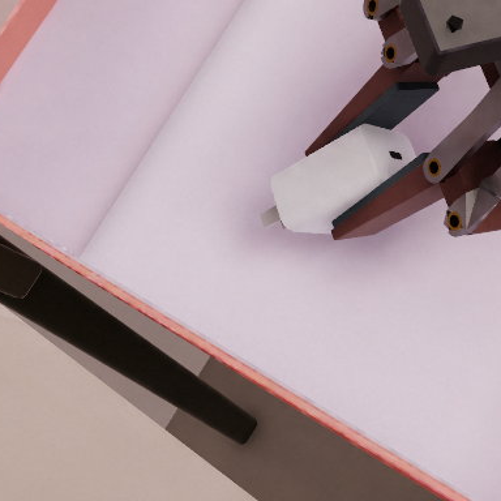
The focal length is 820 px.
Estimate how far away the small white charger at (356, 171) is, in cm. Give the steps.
Real size ≈ 6.7 cm
Opposite edges: (263, 226), (409, 141)
Size in pixels = √((409 - 263)² + (226 - 141)²) = 169 px
Depth = focal length × real size / size in pixels = 820 × 6.7 / 169 = 32.5 cm
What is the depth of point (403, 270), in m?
0.352
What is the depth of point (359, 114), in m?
0.296
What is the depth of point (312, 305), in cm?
36.0
